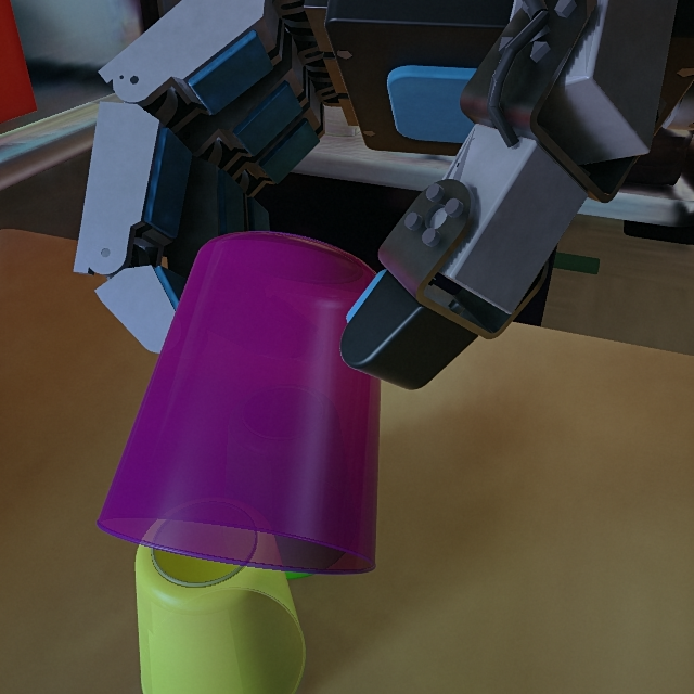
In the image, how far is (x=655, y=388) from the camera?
19.53 inches

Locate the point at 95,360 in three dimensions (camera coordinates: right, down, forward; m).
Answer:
(-0.198, 0.011, 0.519)

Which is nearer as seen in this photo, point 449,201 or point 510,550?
point 449,201

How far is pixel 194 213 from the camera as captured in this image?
23.9 centimetres

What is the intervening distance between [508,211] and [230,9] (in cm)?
12.3

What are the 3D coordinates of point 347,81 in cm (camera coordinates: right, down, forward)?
(0.0, -9.4, 23.4)

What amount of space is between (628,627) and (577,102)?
28.7 centimetres

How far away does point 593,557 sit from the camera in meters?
0.37

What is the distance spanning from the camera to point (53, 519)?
0.39 m

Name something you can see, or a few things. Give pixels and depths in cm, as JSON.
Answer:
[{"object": "purple plastic cup", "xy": [274, 457], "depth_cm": 15.6}]

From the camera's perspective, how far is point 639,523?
0.39m

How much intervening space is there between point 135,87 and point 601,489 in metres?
0.35

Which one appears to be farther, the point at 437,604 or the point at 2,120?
the point at 2,120

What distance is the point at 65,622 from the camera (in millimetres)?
332

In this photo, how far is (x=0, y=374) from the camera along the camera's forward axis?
0.50 meters

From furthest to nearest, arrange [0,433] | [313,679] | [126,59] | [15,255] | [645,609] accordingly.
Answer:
1. [15,255]
2. [0,433]
3. [645,609]
4. [313,679]
5. [126,59]

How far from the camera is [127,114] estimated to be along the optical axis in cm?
21.1

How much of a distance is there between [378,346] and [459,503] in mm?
266
